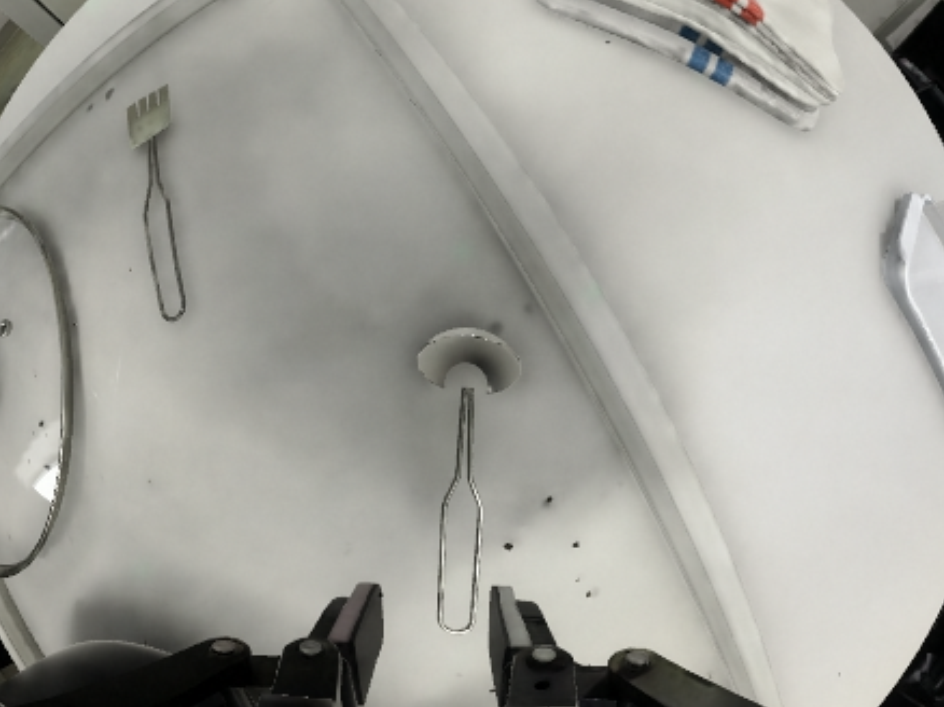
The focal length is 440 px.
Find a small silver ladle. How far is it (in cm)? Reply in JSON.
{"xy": [494, 350], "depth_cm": 16.5}
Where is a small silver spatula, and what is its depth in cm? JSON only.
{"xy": [147, 132], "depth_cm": 18.1}
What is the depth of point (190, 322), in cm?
17.7
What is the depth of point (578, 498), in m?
0.17
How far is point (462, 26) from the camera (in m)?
0.19
